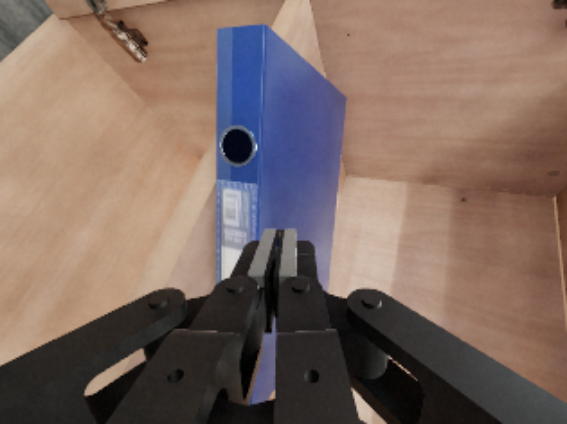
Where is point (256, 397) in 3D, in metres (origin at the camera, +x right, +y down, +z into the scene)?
(-0.020, 0.164, 0.249)

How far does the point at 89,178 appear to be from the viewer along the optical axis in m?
0.553

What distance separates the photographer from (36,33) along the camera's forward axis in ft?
1.567

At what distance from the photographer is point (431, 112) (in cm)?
38.9

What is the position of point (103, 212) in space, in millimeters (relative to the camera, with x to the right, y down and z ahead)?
(-356, -2, 587)

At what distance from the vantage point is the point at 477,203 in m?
0.498

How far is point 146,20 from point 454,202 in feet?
2.023

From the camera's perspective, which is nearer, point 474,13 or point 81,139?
point 474,13

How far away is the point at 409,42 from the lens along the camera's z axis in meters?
0.313

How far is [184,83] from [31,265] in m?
0.406

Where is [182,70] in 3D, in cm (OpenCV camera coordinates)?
(-17.1, -25.3, 49.4)

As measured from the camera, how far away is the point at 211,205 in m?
0.214

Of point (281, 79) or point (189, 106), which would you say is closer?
point (281, 79)

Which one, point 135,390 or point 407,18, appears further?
point 407,18

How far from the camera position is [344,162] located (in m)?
0.577

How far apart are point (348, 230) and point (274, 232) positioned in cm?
47.5

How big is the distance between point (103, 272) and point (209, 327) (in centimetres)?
65.5

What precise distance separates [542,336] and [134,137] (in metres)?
0.828

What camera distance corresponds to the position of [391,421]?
6.2 centimetres

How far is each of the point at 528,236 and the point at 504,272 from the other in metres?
0.082

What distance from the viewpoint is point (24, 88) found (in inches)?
17.73

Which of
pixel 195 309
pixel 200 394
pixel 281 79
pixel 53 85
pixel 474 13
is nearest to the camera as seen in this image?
pixel 200 394

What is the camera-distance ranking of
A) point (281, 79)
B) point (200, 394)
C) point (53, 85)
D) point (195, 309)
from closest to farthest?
1. point (200, 394)
2. point (195, 309)
3. point (281, 79)
4. point (53, 85)
